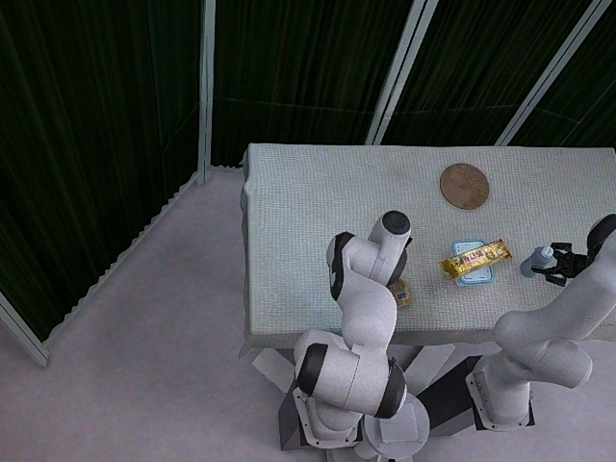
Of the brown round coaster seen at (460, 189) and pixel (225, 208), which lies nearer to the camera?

The brown round coaster seen at (460, 189).

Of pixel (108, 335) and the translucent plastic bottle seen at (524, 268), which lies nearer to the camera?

The translucent plastic bottle seen at (524, 268).

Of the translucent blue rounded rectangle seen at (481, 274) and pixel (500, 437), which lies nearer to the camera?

The translucent blue rounded rectangle seen at (481, 274).

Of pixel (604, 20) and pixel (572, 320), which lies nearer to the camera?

Pixel (572, 320).

